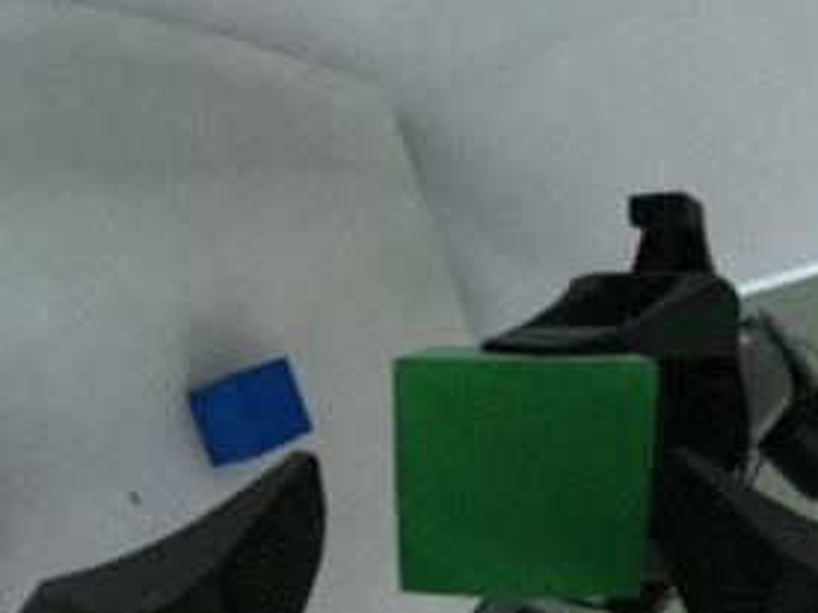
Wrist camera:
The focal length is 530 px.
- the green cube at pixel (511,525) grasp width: 0.049 m
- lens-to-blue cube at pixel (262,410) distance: 0.285 m
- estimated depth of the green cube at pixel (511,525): 0.100 m
